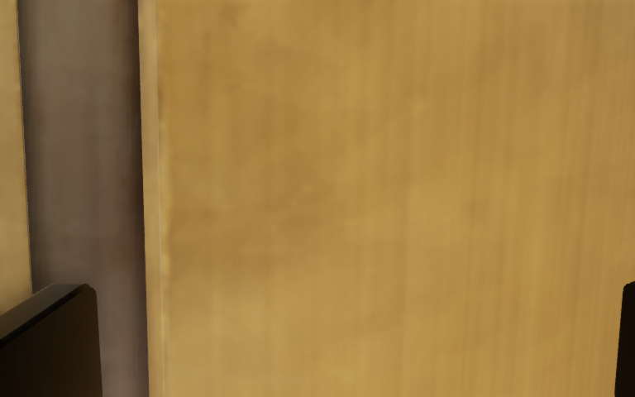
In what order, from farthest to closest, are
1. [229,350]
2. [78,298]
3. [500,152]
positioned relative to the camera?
[500,152], [229,350], [78,298]

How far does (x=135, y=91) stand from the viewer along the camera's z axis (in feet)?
0.397

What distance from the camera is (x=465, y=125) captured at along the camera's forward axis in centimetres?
14.0

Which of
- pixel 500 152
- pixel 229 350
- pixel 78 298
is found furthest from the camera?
pixel 500 152

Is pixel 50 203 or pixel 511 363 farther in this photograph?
pixel 511 363

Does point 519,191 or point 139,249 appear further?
point 519,191

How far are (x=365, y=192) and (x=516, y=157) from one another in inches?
2.14

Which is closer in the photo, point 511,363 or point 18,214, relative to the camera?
point 18,214

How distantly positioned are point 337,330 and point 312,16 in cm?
7.3

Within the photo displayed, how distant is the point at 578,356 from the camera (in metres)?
0.182

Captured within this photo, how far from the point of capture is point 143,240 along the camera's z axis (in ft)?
0.414

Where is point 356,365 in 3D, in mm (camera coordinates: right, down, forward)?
(10, 42, 131)

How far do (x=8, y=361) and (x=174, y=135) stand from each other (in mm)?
51

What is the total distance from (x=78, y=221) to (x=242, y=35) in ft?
0.185

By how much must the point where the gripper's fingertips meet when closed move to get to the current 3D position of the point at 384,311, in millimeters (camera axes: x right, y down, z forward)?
(11, 7, 34)

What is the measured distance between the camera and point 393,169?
0.129 m

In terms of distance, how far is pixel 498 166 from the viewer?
0.486ft

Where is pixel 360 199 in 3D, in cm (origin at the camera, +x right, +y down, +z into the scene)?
(1.0, 0.0, 12.5)

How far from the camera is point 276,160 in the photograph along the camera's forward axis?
11.2 cm

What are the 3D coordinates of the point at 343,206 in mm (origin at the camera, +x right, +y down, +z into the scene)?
(6, 2, 123)

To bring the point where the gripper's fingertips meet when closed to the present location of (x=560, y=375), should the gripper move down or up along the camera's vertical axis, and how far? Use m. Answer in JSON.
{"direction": "down", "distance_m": 0.039}

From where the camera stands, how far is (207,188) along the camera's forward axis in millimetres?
105

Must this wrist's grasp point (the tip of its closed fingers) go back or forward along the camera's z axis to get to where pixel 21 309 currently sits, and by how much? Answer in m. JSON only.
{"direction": "back", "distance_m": 0.029}

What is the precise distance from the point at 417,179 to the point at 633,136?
0.326ft

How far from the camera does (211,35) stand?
0.333ft

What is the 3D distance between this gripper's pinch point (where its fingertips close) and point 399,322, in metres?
0.042
